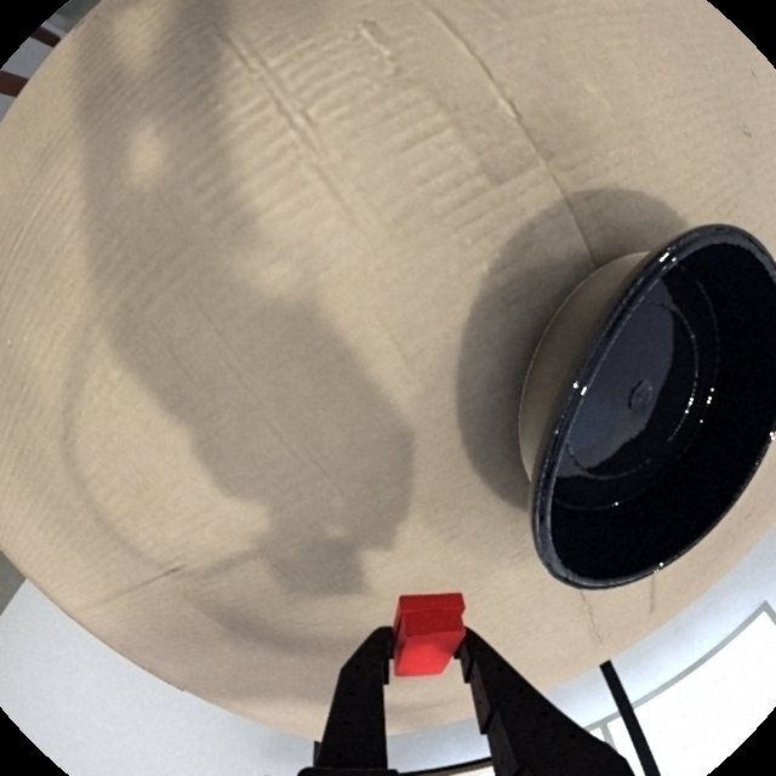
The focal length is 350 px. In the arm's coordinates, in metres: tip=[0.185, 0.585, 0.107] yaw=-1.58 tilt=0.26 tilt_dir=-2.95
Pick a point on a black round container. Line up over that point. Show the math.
Black round container: at (650, 443)
Spot straight below the gripper: (394, 535)
Error right in the image: about 0.122 m
Error up in the image: about 0.039 m
Image right, in the arm's axes = (cos(yaw), sin(yaw)) = (cos(-1.58), sin(-1.58)) = (-0.009, -1.000)
Image up, in the arm's axes = (-sin(yaw), cos(yaw)) = (1.000, -0.009)
Move = error right * image right + error up * image up = 0.122 * (-0.009, -1.000) + 0.039 * (1.000, -0.009) = (0.038, -0.122) m
Target = tip + move = (0.185, 0.585) + (0.038, -0.122) = (0.223, 0.463) m
Distance to move = sqrt(0.038^2 + (-0.122)^2) = 0.128 m
Lined up to begin with (within 0.02 m)? 0.128 >= 0.02, so no
